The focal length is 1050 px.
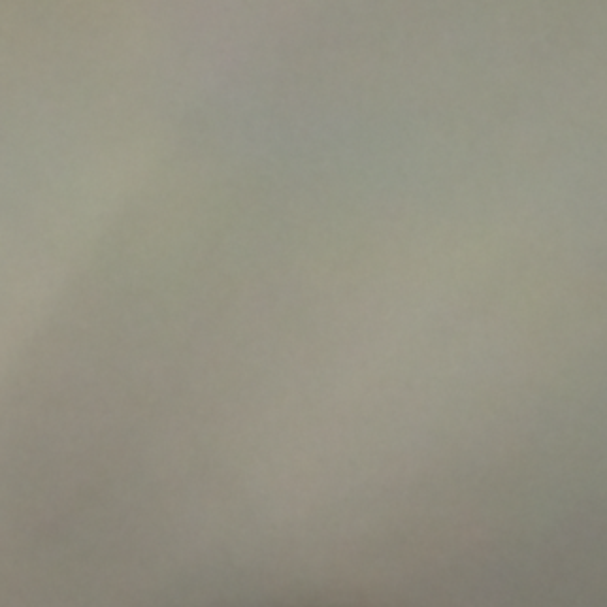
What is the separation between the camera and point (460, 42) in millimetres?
187

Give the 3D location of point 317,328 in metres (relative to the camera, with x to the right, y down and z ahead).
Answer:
(0.002, 0.005, 0.189)

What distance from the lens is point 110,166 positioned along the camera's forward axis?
187 mm

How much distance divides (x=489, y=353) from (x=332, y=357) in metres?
0.03

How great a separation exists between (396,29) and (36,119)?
63 mm

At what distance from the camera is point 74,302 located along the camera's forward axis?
18.7 cm

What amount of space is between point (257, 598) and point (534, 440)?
5.9cm

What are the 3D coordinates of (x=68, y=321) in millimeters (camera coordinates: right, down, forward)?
(-42, 3, 188)

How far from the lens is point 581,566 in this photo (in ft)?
0.63

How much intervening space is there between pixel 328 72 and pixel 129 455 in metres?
0.07

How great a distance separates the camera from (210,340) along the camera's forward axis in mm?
189

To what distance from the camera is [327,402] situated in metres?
0.19

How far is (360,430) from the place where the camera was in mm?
190

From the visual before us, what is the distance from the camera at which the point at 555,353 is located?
190 millimetres

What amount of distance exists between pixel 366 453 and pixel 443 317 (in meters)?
0.03

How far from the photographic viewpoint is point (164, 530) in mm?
190

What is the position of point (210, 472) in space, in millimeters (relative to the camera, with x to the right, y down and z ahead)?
(-17, 31, 190)
